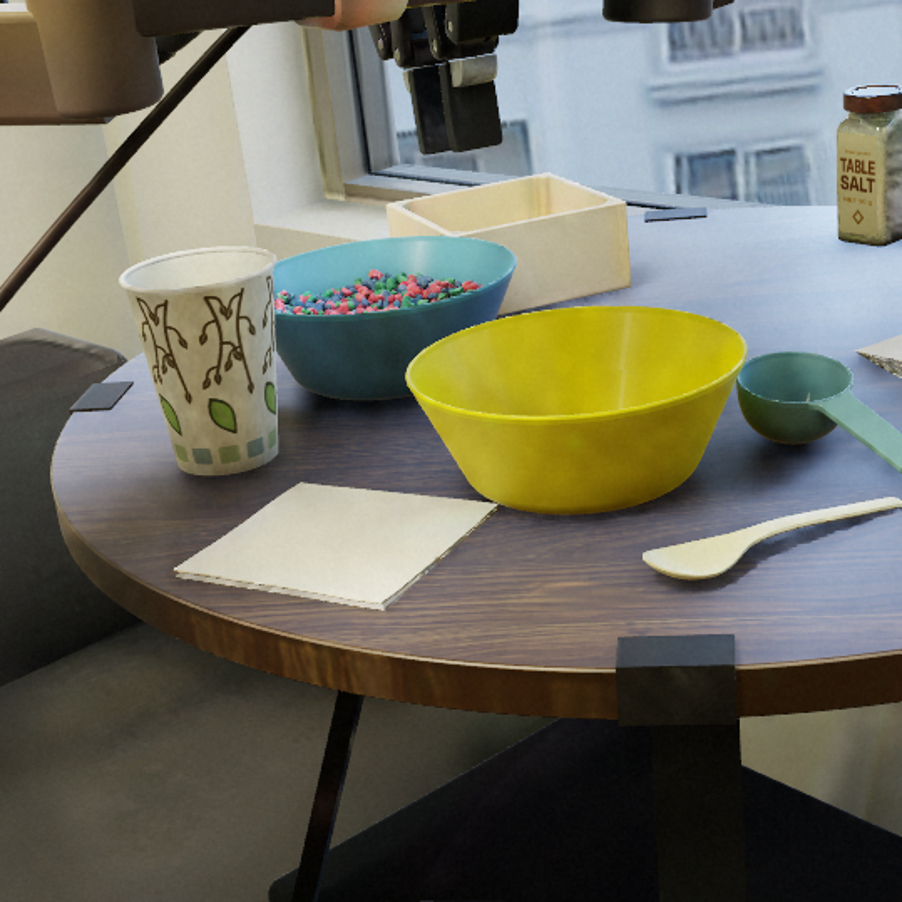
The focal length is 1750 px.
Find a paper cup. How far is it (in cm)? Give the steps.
Position in the image: (225, 367)
Opposite edges: (198, 249), (198, 474)
Size in pixels = 474 - 249 = 225 px
Real size ≈ 13.2 cm
Depth = focal length × real size / size in pixels = 1750 × 13.2 / 225 = 102.7 cm
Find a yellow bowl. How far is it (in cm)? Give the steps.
Position in the image: (616, 420)
Opposite edges: (430, 420), (726, 400)
Size in pixels = √((726 - 430)² + (420 - 400)²) = 297 px
Real size ≈ 14.5 cm
Depth = focal length × real size / size in pixels = 1750 × 14.5 / 297 = 85.4 cm
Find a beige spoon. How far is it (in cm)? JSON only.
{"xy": [690, 566], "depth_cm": 81.0}
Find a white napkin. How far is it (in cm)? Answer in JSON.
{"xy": [340, 554], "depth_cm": 86.4}
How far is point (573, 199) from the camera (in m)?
1.277
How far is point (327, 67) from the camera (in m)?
2.420
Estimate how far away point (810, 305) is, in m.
1.153
